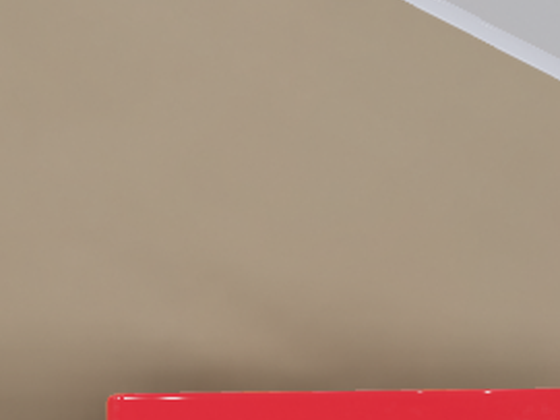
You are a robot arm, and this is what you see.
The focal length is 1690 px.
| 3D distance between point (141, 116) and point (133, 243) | 1.1 centimeters |
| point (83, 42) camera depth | 14.9 centimeters |
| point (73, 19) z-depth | 14.9 centimeters |
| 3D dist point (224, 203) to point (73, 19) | 2.1 centimeters |
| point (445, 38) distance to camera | 14.8 centimeters |
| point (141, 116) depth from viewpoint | 14.7 centimeters |
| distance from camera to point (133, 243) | 14.5 centimeters |
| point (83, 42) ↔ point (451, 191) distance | 3.5 centimeters |
